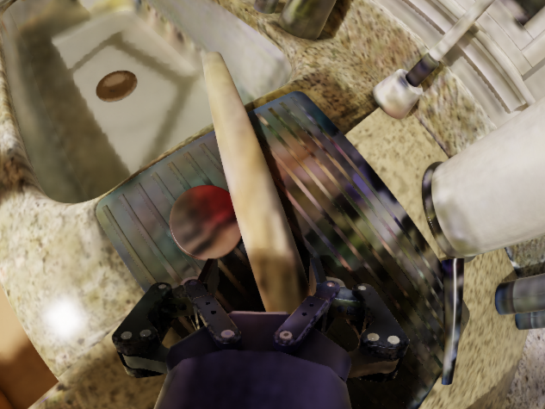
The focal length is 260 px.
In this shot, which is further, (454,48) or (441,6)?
(454,48)

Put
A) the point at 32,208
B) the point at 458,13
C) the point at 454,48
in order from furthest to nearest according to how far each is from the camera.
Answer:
the point at 454,48, the point at 458,13, the point at 32,208

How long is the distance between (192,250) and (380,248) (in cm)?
20.0

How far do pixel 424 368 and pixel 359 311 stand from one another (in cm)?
21.5

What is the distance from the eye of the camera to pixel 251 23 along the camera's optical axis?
1.280 ft

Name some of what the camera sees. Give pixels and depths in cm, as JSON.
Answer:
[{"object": "blue-grey cylinder", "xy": [529, 295], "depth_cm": 25.7}, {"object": "dark utensil", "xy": [457, 282], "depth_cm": 25.9}, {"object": "rolling pin", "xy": [253, 180], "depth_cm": 20.5}, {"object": "paper towel holder", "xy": [432, 217], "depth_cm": 31.9}]

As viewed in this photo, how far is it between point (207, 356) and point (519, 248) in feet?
1.955

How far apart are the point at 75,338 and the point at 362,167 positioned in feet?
1.187

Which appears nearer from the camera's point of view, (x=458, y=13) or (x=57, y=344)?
(x=57, y=344)

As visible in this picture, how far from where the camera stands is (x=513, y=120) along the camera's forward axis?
0.207 metres

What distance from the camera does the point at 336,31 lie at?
40.0 centimetres

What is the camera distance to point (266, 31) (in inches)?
15.08

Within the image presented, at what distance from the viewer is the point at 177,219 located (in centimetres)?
21.3

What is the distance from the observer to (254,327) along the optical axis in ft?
0.381

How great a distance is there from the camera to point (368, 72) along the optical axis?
0.403 metres

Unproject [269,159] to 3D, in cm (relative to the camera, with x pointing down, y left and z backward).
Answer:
(-4.7, 0.4, -26.8)

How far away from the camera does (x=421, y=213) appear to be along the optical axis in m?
0.326

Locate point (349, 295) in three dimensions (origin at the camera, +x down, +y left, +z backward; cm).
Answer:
(5.6, -4.7, -14.7)
